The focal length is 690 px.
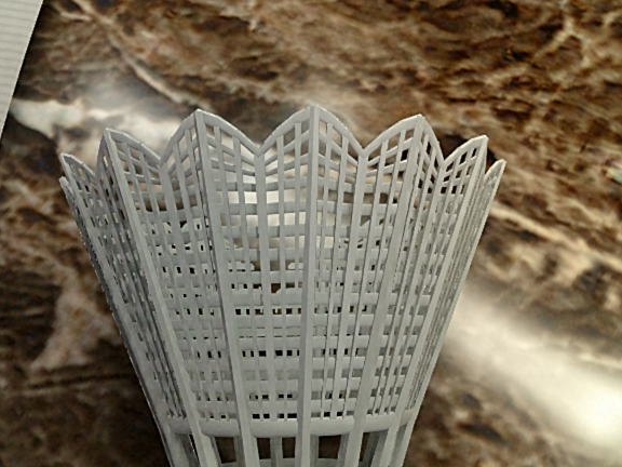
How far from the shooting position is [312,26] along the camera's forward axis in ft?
0.488

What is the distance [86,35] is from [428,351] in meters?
0.102

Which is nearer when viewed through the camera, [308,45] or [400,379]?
[400,379]

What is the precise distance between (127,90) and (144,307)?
0.071 metres

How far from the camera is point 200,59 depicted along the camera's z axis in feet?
0.473

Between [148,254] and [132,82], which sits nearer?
[148,254]

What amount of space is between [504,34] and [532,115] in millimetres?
21

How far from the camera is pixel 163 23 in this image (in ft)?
0.485

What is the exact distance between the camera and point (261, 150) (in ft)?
0.240

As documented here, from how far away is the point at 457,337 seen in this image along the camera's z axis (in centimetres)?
12.3

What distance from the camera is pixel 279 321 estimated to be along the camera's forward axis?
78mm

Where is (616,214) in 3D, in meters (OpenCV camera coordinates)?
(0.058, -0.004, 0.133)

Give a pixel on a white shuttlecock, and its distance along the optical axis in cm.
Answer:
[134, 282], 8.3 cm

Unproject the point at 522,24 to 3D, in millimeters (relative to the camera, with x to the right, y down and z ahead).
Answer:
(46, -45, 151)

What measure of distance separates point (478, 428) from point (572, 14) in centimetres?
9.3

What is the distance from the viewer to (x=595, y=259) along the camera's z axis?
12.9 cm

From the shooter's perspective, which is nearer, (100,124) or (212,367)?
(212,367)

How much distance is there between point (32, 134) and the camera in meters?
0.136
